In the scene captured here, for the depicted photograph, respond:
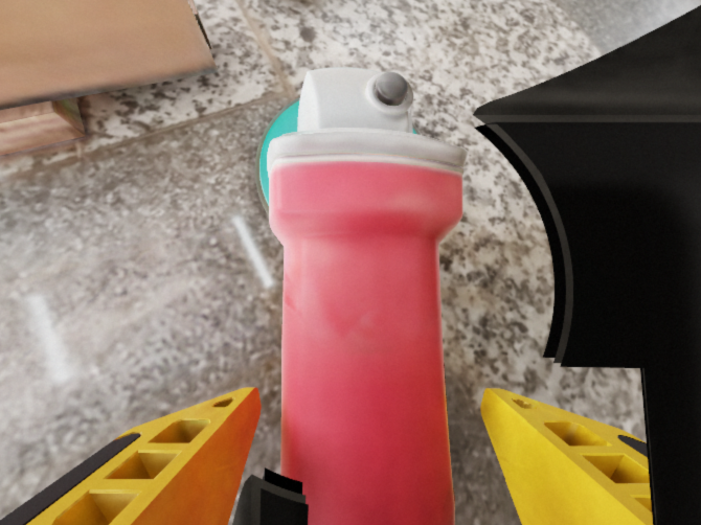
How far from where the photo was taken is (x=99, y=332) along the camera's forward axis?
0.144m

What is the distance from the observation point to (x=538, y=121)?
14 mm

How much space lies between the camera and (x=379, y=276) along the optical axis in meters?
0.076

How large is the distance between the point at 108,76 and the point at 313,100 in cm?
14.6

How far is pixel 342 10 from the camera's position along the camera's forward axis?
0.736 ft

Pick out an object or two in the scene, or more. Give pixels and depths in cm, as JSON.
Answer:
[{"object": "red angle grinder", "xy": [376, 363], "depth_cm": 7.3}]

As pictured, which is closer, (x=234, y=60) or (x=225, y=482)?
(x=225, y=482)

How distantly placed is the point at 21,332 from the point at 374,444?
0.205 meters

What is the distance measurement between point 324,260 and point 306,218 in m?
0.015

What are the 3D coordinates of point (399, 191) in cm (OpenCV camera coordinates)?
(1.5, -2.2, 7.3)

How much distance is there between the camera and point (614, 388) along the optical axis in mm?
166

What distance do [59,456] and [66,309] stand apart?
0.252 feet

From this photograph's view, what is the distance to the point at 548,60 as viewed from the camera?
0.238 metres

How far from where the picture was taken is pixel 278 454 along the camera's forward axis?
13.8cm

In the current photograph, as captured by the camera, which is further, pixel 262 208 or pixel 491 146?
pixel 491 146

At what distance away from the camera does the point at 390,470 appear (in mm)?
71

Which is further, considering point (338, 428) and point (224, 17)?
point (224, 17)

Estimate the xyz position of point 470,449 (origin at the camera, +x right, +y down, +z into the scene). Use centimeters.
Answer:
(7.5, 11.6, 14.8)
